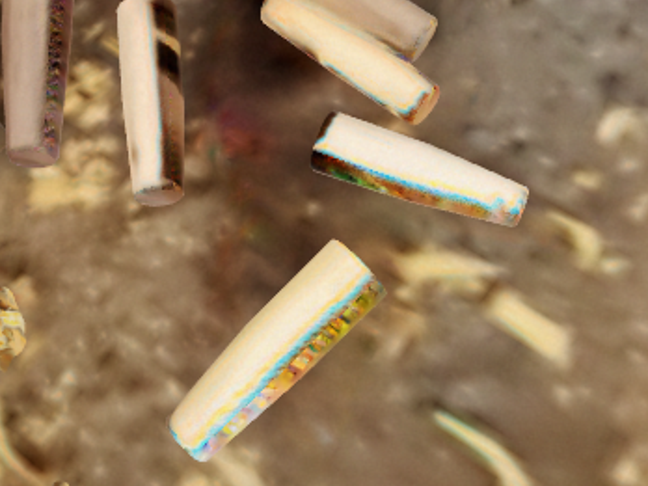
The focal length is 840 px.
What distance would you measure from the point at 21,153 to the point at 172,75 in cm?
11.5

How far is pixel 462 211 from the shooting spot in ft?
1.812

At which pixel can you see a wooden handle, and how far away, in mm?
(140, 60), 583 mm

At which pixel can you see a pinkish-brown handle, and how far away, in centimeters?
(38, 92), 58.8 centimeters

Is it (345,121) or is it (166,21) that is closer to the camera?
(345,121)

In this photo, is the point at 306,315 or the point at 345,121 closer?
the point at 306,315

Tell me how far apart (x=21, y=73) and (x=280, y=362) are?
27.7 centimetres

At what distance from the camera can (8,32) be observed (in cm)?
60.1

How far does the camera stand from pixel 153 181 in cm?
56.0

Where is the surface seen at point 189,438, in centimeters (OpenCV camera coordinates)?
(-7.8, 11.3, 50.4)

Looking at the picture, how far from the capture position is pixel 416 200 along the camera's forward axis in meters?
0.556

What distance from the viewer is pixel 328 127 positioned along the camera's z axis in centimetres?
55.2

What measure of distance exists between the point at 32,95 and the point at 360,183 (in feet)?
0.776

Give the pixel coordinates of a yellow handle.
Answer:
[336, 302]

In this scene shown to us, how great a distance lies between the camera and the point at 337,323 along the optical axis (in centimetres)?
51.6

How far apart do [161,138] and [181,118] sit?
0.090 feet

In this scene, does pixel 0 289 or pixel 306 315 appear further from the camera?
pixel 0 289

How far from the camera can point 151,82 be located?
578 mm

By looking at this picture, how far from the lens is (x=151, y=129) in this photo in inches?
22.41

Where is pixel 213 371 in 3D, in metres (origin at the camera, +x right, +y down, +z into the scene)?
(-0.066, 0.077, 0.515)
